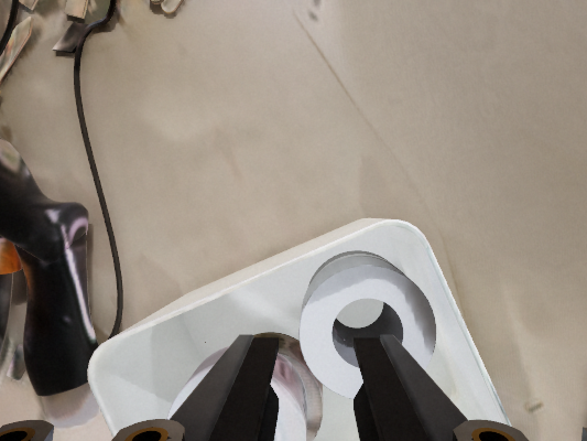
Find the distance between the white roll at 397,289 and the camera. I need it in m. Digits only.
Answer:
0.155
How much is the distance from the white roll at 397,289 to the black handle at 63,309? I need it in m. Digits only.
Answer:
0.158
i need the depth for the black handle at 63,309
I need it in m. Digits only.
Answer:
0.200
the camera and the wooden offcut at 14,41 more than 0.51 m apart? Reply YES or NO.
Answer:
NO
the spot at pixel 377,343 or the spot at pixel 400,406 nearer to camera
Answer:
spot at pixel 400,406
